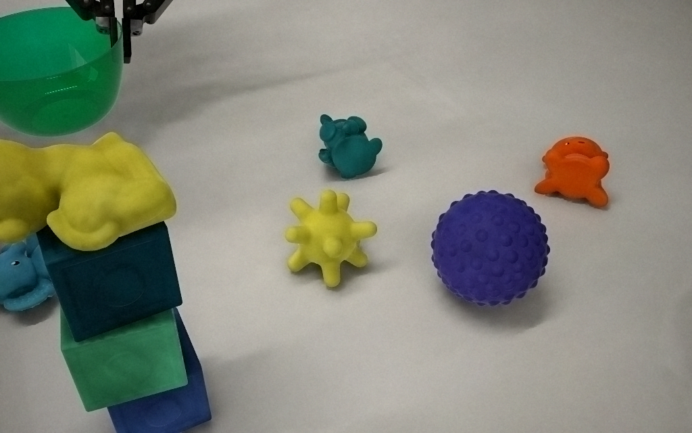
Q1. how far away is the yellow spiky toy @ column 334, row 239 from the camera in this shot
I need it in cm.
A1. 45.0 centimeters

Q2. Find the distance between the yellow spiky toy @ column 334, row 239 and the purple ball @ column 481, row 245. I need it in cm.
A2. 10.7 centimeters

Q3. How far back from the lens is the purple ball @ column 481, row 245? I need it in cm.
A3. 41.4 centimeters

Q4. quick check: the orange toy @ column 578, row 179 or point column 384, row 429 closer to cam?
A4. Point column 384, row 429

